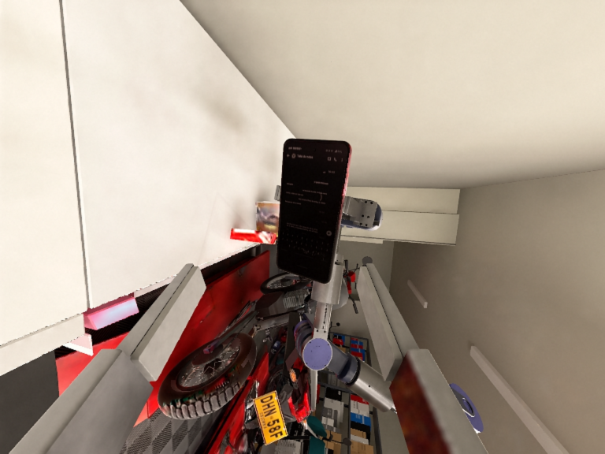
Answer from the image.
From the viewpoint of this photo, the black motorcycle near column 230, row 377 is 43.8 in away.
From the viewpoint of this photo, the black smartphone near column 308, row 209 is 9.4 in away.
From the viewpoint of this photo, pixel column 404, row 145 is 38.1 in away.
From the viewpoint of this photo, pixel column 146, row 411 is 48.4 in away.
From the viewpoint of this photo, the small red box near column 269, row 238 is 16.7 in away.
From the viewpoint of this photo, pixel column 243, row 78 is 17.8 in away.
